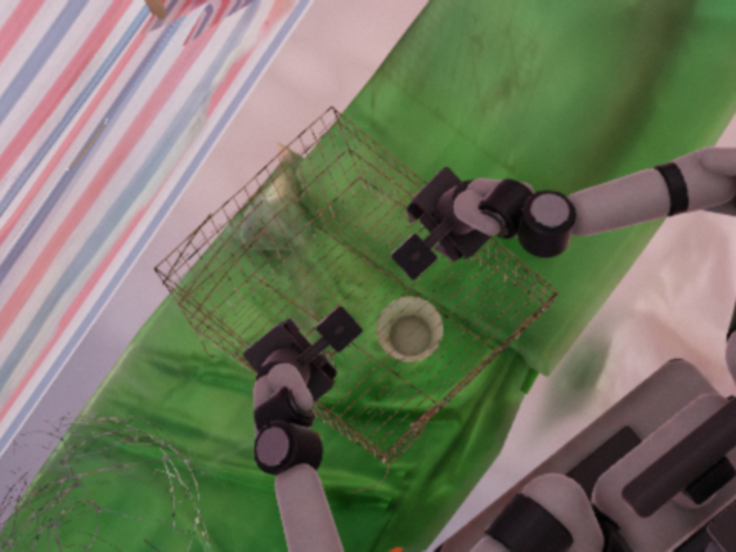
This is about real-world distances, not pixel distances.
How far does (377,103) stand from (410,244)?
0.541m

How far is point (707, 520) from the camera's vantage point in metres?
3.444

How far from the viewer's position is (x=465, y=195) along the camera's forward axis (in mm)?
3539

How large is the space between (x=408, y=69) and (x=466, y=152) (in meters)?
0.143

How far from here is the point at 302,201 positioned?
4062mm

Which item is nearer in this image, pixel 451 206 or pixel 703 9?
pixel 451 206

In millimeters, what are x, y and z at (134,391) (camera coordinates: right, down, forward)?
(-322, 159, 4033)

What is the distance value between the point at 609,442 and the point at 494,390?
25.5 centimetres

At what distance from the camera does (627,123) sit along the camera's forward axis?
4.036m

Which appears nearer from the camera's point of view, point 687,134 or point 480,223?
point 480,223

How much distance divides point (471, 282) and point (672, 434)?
25.88 inches

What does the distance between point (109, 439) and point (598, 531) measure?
35.59 inches

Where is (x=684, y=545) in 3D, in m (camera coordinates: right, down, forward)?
(0.379, 0.322, 3.503)

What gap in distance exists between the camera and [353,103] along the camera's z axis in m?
4.055

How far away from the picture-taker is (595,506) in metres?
3.423

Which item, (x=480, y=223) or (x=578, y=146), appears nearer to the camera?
(x=480, y=223)

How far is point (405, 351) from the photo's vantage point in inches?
152.13

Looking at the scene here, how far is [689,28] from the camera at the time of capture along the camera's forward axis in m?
4.062

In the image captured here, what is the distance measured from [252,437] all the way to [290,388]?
54.9 cm

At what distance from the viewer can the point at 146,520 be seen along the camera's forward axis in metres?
3.996

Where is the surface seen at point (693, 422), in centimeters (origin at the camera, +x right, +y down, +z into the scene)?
(37.9, 17.0, 340.0)
